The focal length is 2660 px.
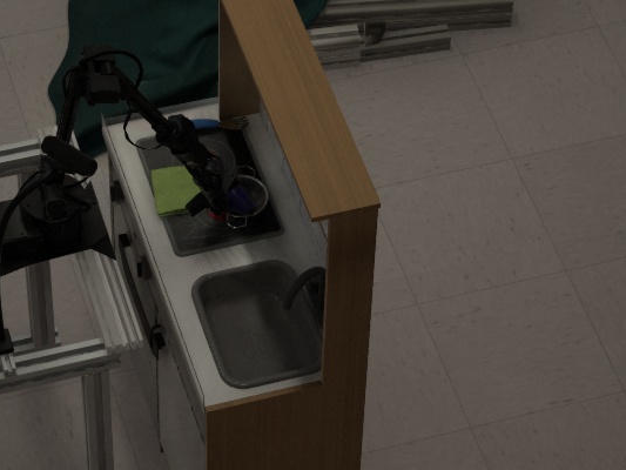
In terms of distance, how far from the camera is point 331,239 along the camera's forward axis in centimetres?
402.7

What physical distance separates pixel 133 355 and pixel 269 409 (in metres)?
0.675

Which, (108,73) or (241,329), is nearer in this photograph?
(108,73)

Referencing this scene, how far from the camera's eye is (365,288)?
13.597 feet

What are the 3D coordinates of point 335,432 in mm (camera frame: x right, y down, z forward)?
(37, 328, 4412)

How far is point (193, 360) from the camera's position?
14.197 ft

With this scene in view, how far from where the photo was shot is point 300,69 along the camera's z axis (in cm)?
417.6

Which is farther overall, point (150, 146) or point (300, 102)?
point (150, 146)

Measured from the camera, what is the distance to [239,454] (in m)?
4.373

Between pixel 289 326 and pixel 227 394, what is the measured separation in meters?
0.216

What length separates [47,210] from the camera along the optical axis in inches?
169.92

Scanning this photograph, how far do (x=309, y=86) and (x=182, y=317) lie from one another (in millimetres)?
482

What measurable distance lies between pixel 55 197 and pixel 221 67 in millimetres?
440

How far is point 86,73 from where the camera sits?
414.4 cm

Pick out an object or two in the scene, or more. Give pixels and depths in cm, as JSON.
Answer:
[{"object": "silver pot", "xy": [255, 185], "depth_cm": 453.1}, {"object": "fork", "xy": [209, 123], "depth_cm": 464.2}]

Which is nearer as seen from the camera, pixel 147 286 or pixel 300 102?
pixel 300 102

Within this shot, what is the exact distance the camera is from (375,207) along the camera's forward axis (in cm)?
400.2

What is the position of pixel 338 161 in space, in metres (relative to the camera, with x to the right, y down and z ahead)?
(0.039, -0.112, 4.052)
